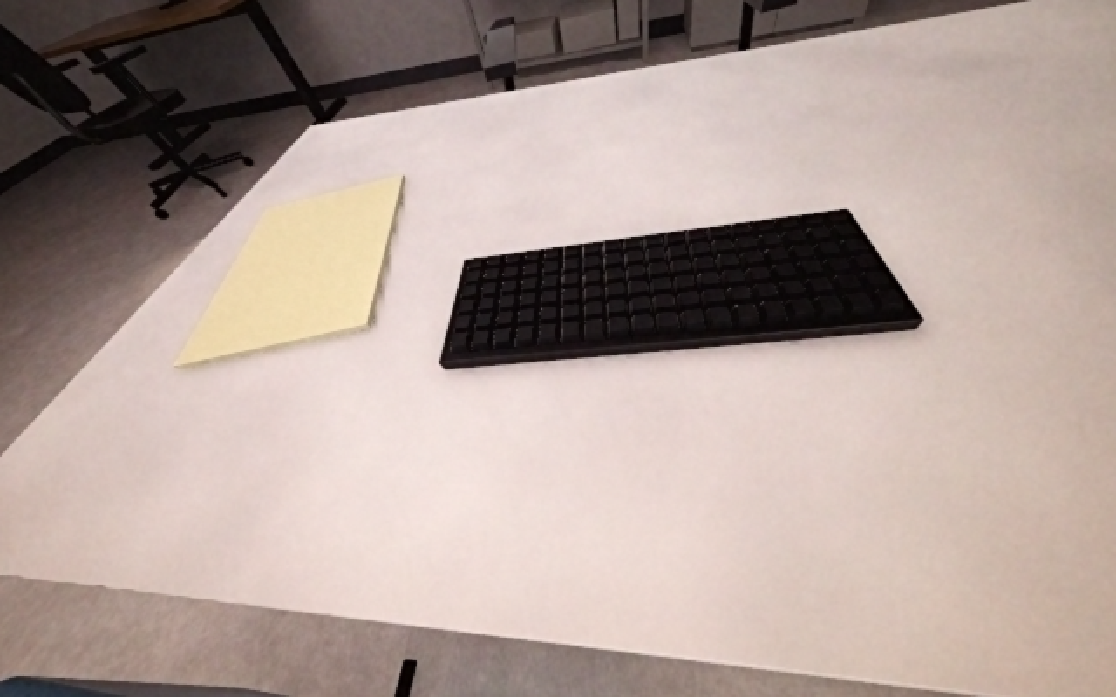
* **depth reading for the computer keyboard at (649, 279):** 338 millimetres.
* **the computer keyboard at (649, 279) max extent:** 349 millimetres.
